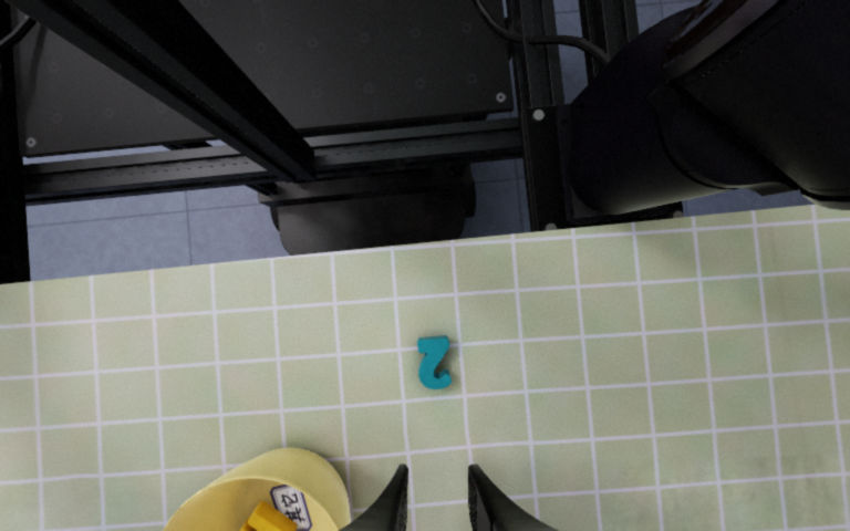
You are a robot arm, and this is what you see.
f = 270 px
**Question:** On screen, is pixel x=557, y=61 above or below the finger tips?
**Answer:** In the 2D image, pixel x=557, y=61 is above the finger tips.

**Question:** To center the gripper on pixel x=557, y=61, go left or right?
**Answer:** The lateral correction needed for pixel x=557, y=61 is to the right.

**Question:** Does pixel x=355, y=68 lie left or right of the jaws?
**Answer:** Pixel x=355, y=68 lies to the gripper's left.

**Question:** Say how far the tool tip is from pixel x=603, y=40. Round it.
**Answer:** Pixel x=603, y=40 sits 37 centimetres from the gripper's fingertips.

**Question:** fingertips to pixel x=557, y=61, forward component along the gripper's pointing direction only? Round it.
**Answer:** Measured along the approach axis, the fingertips are short of pixel x=557, y=61 by 6 centimetres.

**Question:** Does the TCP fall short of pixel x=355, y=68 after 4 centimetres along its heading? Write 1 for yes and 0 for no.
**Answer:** 1

